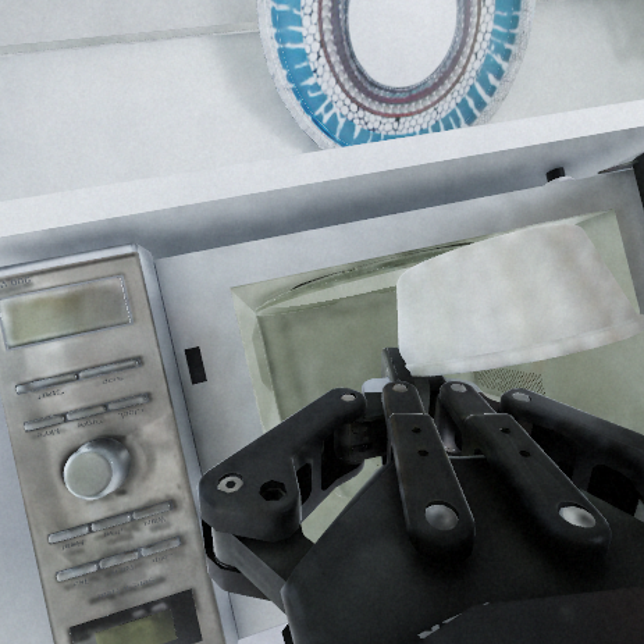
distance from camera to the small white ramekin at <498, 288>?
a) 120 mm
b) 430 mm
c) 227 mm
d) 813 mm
a
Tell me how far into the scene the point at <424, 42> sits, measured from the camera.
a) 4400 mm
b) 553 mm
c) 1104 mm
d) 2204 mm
b
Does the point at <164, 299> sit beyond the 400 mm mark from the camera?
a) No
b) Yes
a
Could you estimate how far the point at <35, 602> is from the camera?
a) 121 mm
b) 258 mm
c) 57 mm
b
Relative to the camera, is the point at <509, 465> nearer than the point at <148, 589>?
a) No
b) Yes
b
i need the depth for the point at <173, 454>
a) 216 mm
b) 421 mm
a
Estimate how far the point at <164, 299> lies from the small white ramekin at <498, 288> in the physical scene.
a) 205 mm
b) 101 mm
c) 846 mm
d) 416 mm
a
